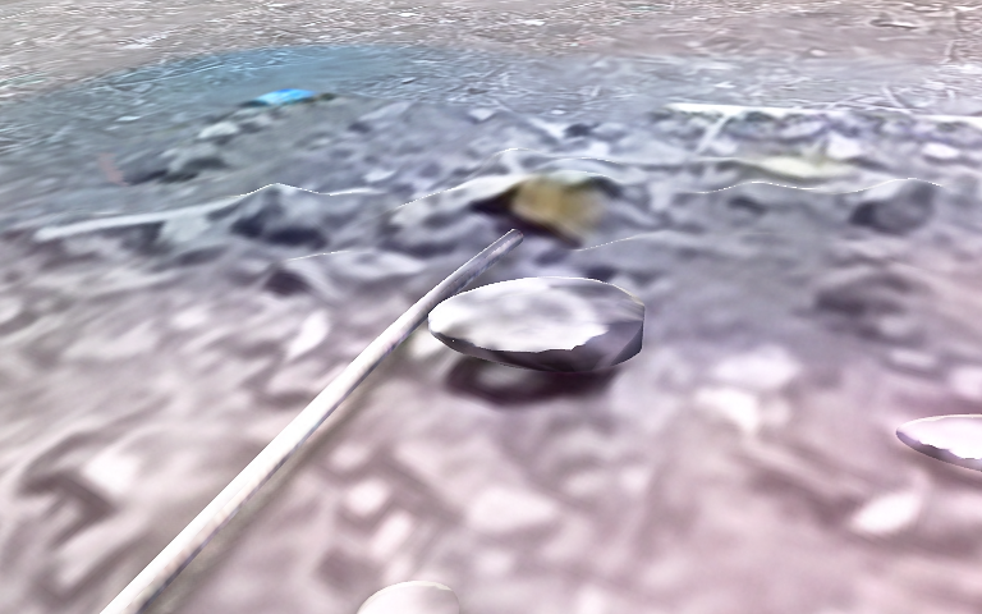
the grey stone seen at [579, 324] depth estimate: 21.9 centimetres
the grey stone seen at [579, 324] - width: 2.6 centimetres
the grey stone seen at [579, 324] longest visible dimension: 6.0 centimetres
est. distance the grey stone seen at [579, 324] to the loose stone seen at [951, 435]: 9.1 centimetres
the long pale stick distance from lens: 19.5 centimetres
